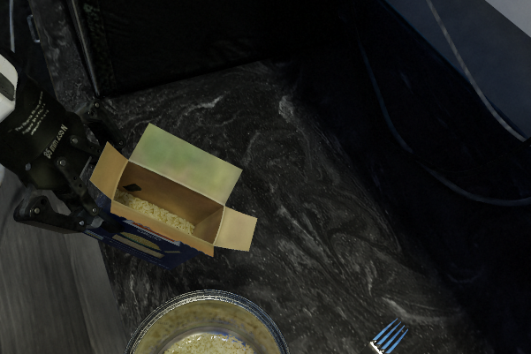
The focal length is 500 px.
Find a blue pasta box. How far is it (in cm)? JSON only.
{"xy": [206, 181], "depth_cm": 50.2}
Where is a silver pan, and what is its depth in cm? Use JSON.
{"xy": [213, 307], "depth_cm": 57.3}
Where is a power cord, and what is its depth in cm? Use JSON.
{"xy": [357, 33], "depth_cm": 96.6}
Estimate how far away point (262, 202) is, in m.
0.747
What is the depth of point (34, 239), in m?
1.634
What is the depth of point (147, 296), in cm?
64.8
